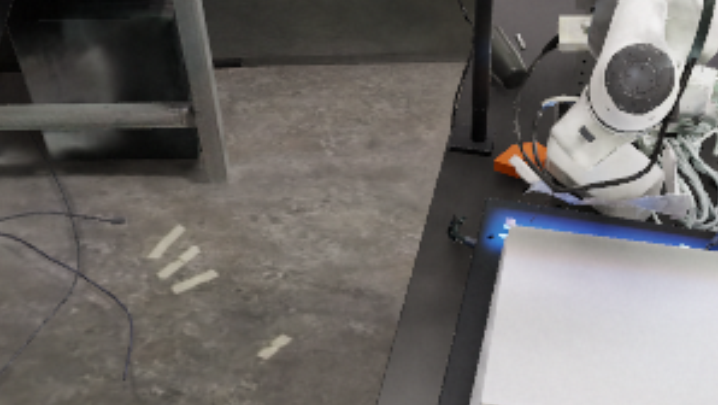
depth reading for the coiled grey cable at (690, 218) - 1.5 m.
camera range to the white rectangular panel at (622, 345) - 1.3 m.
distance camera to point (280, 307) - 2.5 m.
